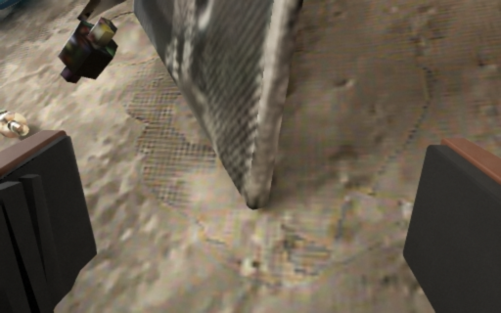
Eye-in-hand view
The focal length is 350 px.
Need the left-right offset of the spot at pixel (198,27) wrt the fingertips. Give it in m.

Left: 0.024 metres

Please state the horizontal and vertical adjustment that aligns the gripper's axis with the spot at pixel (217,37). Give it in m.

Left: 0.014 metres and up: 0.024 metres

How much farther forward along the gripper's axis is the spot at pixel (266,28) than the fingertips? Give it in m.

0.048 metres

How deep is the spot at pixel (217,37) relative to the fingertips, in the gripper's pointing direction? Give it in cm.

7.6 centimetres

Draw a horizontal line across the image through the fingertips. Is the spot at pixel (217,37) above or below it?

Above

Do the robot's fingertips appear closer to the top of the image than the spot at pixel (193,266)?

Yes

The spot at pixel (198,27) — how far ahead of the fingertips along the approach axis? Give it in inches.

3.6 inches

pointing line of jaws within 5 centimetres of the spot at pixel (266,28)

Yes

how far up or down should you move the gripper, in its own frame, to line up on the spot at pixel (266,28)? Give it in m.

Up: 0.029 metres

